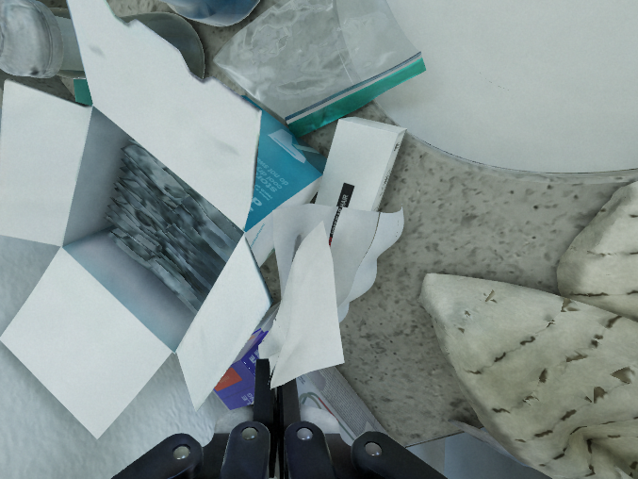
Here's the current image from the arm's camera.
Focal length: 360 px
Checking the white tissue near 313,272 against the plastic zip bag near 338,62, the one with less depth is the white tissue.
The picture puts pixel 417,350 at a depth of 334 millimeters.
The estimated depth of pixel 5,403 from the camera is 208 millimeters.
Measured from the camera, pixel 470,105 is 335 millimeters away.
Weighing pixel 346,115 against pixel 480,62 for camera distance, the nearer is pixel 346,115.
